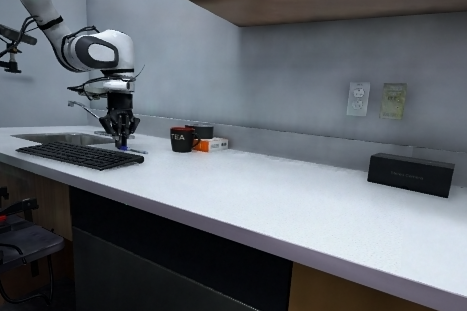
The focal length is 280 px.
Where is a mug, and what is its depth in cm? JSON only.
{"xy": [177, 134], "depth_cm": 99.4}
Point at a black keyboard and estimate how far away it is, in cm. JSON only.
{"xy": [71, 154], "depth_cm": 78.2}
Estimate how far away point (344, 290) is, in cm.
39.4
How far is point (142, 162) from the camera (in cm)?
80.5
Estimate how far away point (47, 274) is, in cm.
152.7
